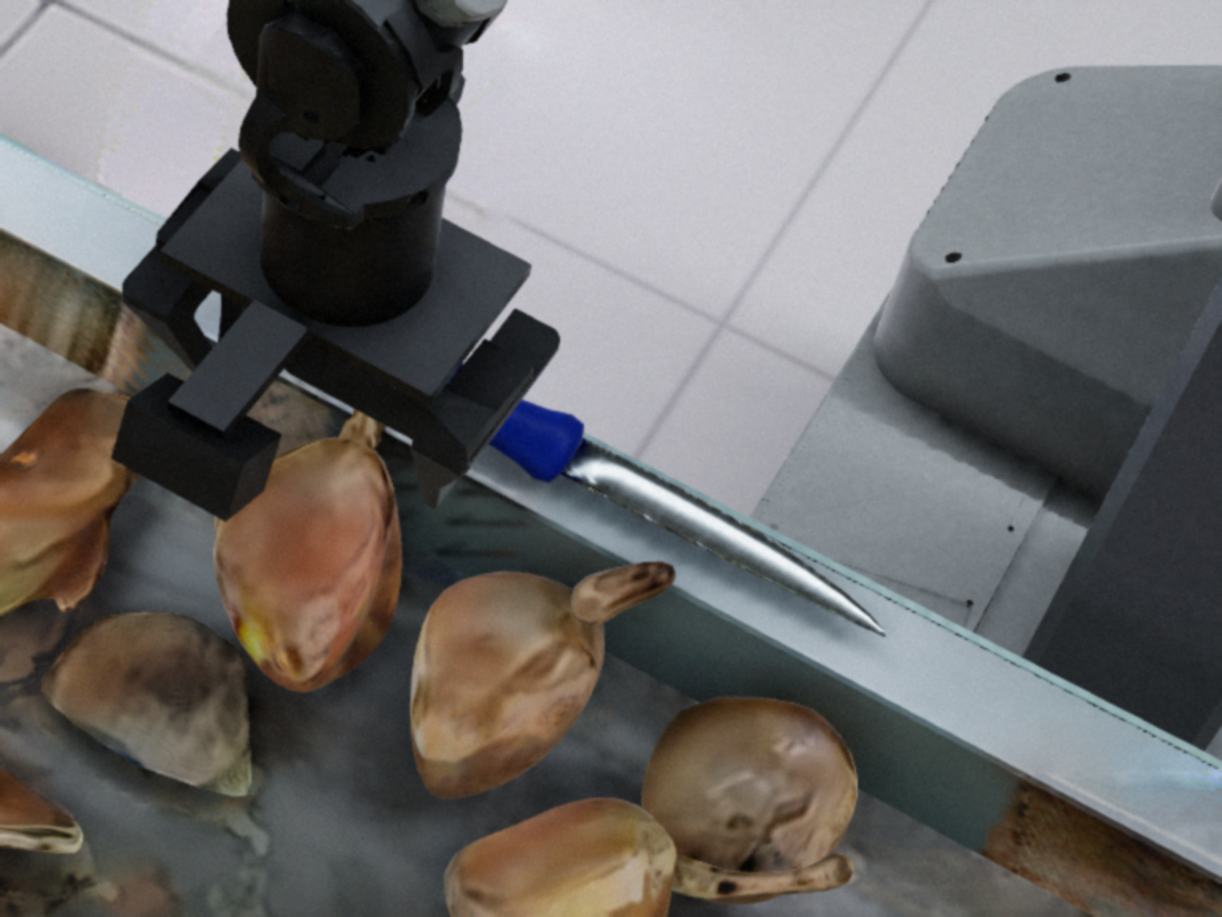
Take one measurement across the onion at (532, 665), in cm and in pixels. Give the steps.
Actual size ≈ 6.7 cm
Endpoints: (437, 598), (585, 703)
Size in the image = √((585 − 437)² + (703 − 598)²) = 181 px
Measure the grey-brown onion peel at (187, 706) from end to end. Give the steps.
Actual size ≈ 7.8 cm
Endpoints: (80, 635), (249, 748)
Size in the image = √((249 − 80)² + (748 − 635)²) = 203 px
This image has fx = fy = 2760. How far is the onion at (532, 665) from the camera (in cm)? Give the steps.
Depth = focal length × actual size ÷ size in the image = 2760 × 6.7 ÷ 181 = 102.2 cm
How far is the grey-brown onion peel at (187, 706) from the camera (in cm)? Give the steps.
Depth = focal length × actual size ÷ size in the image = 2760 × 7.8 ÷ 203 = 106.0 cm
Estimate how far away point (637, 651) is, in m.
1.06
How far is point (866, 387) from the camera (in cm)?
179.3
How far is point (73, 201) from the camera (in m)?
1.08
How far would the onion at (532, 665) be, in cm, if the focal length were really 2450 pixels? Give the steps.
Depth = focal length × actual size ÷ size in the image = 2450 × 6.7 ÷ 181 = 90.7 cm
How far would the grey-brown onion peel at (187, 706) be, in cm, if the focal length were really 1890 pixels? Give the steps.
Depth = focal length × actual size ÷ size in the image = 1890 × 7.8 ÷ 203 = 72.6 cm
